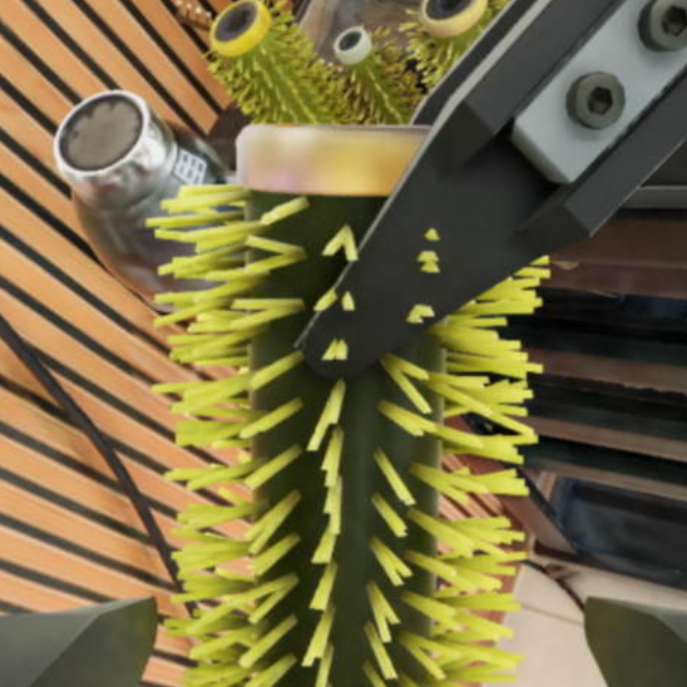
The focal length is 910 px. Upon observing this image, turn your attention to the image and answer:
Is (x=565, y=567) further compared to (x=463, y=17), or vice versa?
(x=565, y=567)

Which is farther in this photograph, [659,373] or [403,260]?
[659,373]

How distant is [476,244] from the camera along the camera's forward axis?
0.105 metres

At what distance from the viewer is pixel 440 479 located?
0.121 metres

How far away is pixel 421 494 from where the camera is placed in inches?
5.06

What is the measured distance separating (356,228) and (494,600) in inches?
2.49

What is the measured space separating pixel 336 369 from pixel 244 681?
6.8cm

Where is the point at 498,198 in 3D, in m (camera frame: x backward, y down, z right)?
(-0.103, -0.016, 0.018)

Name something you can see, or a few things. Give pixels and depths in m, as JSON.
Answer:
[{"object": "small green round brush", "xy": [373, 86], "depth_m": 0.465}, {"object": "black cord", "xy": [48, 379], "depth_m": 0.549}]

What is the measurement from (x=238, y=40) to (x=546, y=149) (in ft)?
1.287

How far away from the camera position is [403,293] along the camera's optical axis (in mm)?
108

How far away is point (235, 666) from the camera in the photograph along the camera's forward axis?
0.133 metres

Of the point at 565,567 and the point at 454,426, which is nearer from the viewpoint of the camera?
the point at 454,426

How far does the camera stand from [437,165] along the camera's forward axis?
102mm

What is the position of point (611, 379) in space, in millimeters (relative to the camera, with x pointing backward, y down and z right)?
(-708, 29, 210)

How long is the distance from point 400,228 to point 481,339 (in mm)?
19

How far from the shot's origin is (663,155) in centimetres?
9.6

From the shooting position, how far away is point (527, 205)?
0.103 m
